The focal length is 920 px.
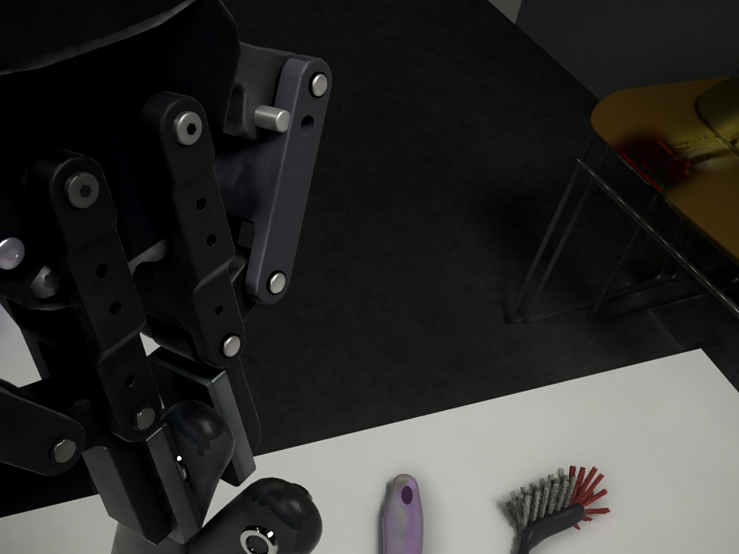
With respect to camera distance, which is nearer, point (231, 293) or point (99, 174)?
point (99, 174)

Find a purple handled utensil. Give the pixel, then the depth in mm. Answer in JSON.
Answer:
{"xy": [402, 494], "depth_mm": 674}

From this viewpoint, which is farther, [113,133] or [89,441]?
[89,441]

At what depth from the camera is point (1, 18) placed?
12.9cm

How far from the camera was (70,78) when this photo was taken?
163 mm

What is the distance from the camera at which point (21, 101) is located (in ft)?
0.514

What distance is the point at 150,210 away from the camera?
18.6cm

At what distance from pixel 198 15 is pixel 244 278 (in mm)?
64

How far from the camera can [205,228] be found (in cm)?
19.0

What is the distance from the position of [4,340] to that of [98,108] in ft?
2.003

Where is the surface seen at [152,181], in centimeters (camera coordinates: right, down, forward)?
(-4.3, -1.9, 18.4)

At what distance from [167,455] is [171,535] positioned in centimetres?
2.8

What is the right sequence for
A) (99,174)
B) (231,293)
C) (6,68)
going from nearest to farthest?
(6,68) → (99,174) → (231,293)

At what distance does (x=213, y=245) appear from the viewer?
19.3cm

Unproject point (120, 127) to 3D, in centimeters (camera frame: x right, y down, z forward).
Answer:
(-4.7, -2.8, 17.4)

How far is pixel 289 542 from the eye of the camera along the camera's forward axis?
21.0cm

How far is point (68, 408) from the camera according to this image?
18.7 cm
